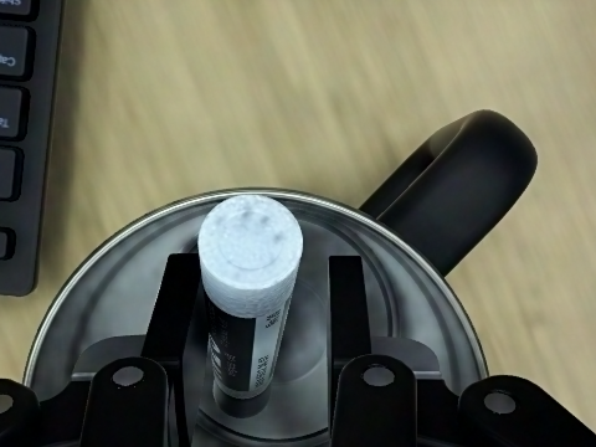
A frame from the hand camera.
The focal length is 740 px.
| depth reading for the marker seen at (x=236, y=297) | 13.0cm |
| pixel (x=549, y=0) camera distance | 24.7cm |
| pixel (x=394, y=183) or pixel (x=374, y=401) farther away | Pixel (x=394, y=183) |
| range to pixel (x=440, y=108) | 24.9cm |
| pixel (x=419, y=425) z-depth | 11.5cm |
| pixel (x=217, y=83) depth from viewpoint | 24.9cm |
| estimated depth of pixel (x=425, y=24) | 24.8cm |
